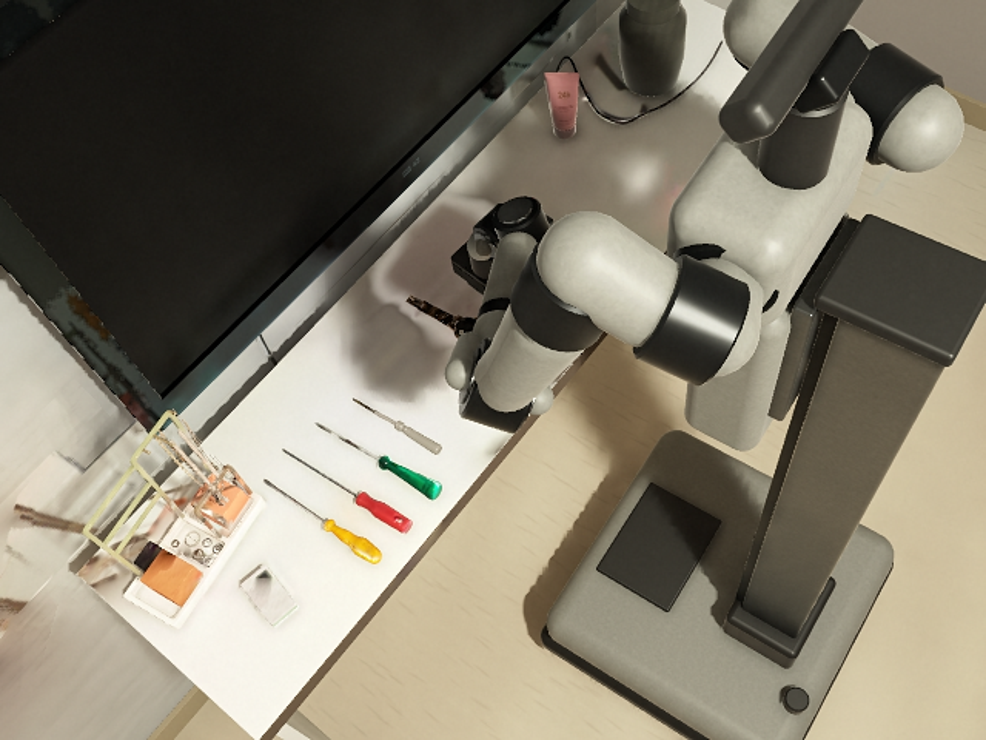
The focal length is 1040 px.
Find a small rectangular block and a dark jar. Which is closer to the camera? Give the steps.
Small rectangular block: pixel (284, 606), depth ≈ 133.0 cm
Dark jar: pixel (664, 40), depth ≈ 158.2 cm
Compare the depths: 133.0 < 158.2
Answer: small rectangular block
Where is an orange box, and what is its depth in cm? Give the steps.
Position in the image: (184, 577)
Endpoints: (151, 563), (192, 591)
Size in the image = √((192 - 151)² + (591 - 563)²) = 50 px
Physical size ≈ 6.4 cm
Depth = focal length × physical size / size in the image = 1040 × 6.4 / 50 = 133.1 cm
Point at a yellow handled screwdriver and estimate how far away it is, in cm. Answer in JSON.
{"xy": [347, 538], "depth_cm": 136.3}
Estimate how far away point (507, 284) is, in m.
1.192
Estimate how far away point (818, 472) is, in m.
1.191
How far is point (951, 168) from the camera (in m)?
2.458
